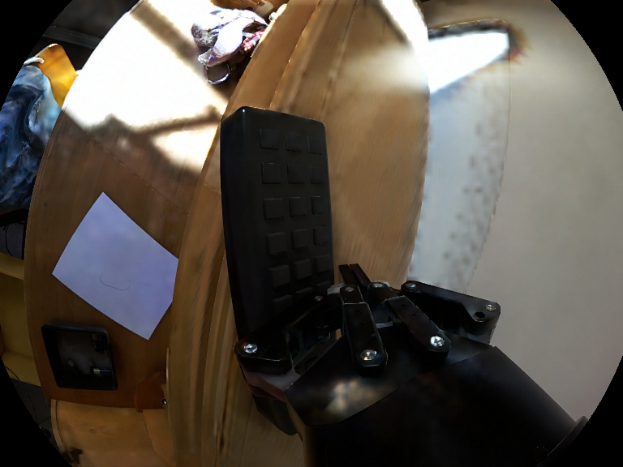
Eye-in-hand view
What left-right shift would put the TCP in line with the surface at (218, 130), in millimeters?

102 millimeters to the left

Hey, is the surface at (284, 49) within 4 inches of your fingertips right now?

no

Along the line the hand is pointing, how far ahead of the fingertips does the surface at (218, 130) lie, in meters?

0.028 meters

